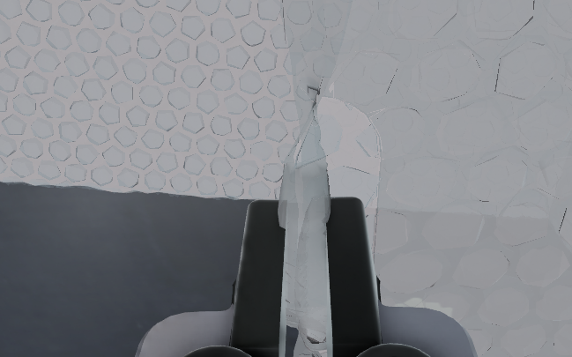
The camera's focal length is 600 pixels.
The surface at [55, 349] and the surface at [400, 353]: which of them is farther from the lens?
the surface at [55, 349]

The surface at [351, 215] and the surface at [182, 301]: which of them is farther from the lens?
the surface at [182, 301]

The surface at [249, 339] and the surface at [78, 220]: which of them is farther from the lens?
the surface at [78, 220]

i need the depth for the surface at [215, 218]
287 mm

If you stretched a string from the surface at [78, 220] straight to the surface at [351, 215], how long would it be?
218 mm

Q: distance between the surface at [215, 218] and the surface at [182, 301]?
56 mm

